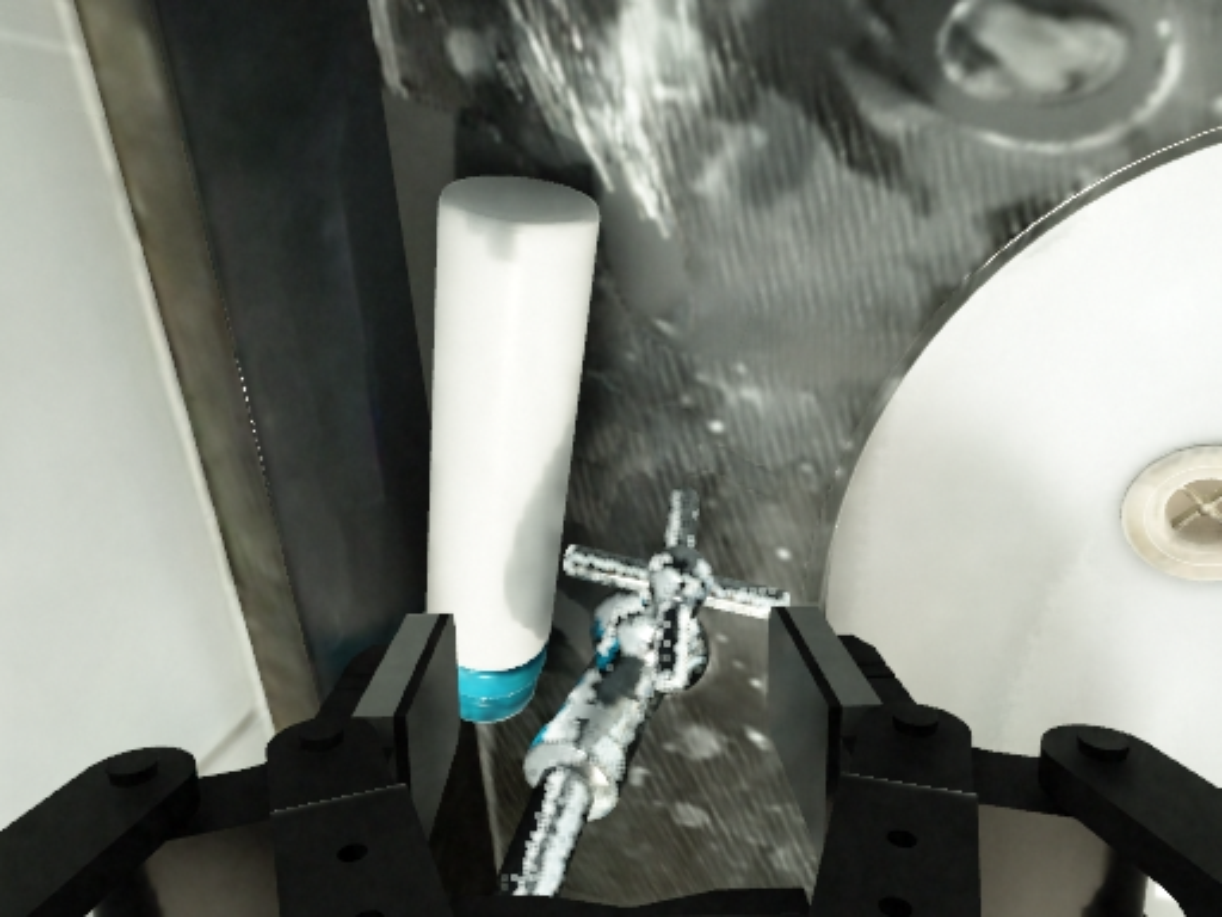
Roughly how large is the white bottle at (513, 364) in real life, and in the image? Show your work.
Real size ~ 14.4 cm
Edges: (504, 668), (519, 177)
Apparent size = sqrt((519 - 504)**2 + (668 - 177)**2) = 491 px
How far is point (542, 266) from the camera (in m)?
0.229
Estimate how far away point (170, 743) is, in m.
0.250
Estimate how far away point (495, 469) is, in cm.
25.7
